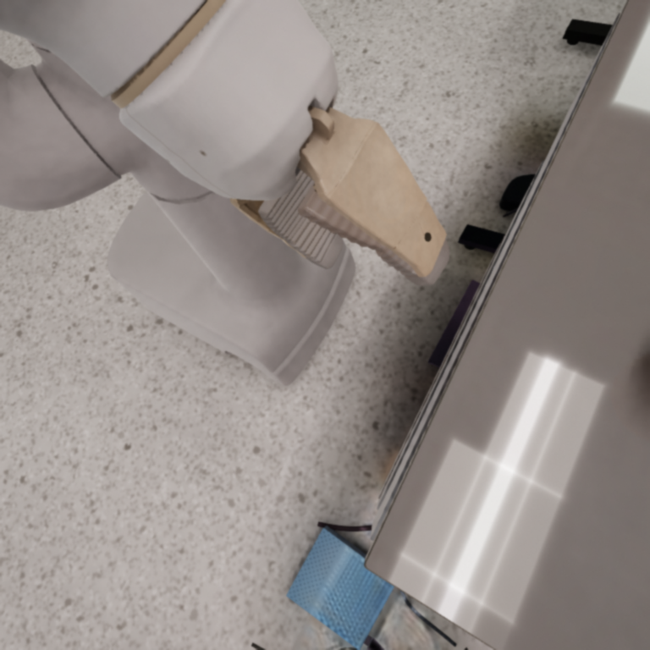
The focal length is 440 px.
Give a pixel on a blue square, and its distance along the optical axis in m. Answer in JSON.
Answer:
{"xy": [341, 586], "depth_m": 0.923}

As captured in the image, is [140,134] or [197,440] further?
[197,440]

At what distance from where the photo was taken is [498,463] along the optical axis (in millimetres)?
242

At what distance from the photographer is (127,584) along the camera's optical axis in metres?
1.033

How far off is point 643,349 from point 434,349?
86.4cm

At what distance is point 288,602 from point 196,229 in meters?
0.843

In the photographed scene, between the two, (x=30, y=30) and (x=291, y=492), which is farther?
(x=291, y=492)

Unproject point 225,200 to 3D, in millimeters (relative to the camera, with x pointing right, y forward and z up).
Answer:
(-135, 593, 170)

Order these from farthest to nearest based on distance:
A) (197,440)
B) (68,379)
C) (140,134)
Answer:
1. (68,379)
2. (197,440)
3. (140,134)

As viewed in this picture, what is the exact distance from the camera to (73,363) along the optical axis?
1237mm

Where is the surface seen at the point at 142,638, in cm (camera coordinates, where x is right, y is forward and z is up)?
(-41.6, 99.3, -71.5)

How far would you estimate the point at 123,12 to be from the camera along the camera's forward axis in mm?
141

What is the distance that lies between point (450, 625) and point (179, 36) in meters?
1.120

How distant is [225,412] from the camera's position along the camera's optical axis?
1.137 m

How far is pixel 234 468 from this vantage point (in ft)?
3.571

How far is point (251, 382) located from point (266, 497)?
0.288m

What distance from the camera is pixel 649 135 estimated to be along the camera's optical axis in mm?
296

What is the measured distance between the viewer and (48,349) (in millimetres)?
1261
